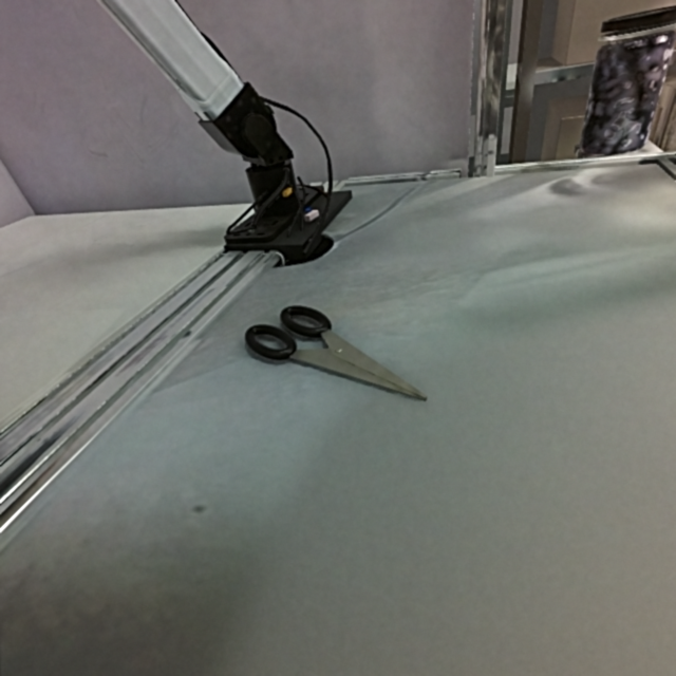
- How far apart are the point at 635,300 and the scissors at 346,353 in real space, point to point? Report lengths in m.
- 0.215 m
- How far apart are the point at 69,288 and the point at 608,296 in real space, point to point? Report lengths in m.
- 0.603 m
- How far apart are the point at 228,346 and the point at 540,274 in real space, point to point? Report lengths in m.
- 0.272 m
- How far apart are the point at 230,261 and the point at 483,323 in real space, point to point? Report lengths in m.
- 0.301 m
